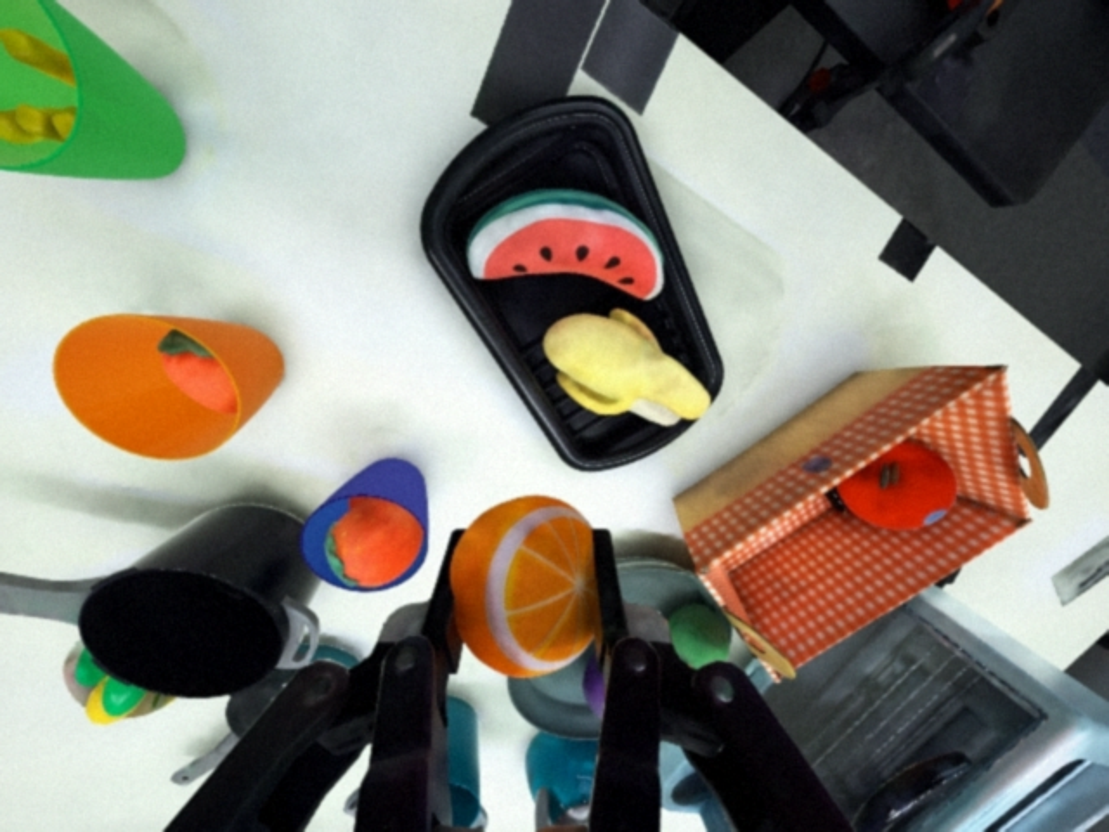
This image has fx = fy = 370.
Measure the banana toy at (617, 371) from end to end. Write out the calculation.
Physical size ≈ 11.2 cm
Opposite edges: (566, 317), (667, 424)
Size in pixels = √((667 − 566)² + (424 − 317)²) = 147 px
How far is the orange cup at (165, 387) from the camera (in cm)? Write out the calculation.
Physical size ≈ 7.9 cm
Opposite edges: (160, 459), (172, 315)
Size in pixels = √((172 − 160)² + (459 − 315)²) = 144 px
Distance from the camera = focal length × physical size / size in pixels = 370 × 7.9 / 144 = 20.3 cm
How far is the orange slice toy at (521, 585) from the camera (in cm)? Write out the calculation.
Physical size ≈ 4.4 cm
Opposite edges: (450, 585), (594, 585)
Size in pixels = 594 − 450 = 144 px
Distance from the camera = focal length × physical size / size in pixels = 370 × 4.4 / 144 = 11.3 cm
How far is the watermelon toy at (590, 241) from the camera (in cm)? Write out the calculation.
Physical size ≈ 11.8 cm
Opposite edges: (475, 227), (659, 250)
Size in pixels = √((659 − 475)² + (250 − 227)²) = 185 px
Distance from the camera = focal length × physical size / size in pixels = 370 × 11.8 / 185 = 23.6 cm
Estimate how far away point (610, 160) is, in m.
0.246
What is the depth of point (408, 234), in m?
0.252
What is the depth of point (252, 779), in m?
0.070
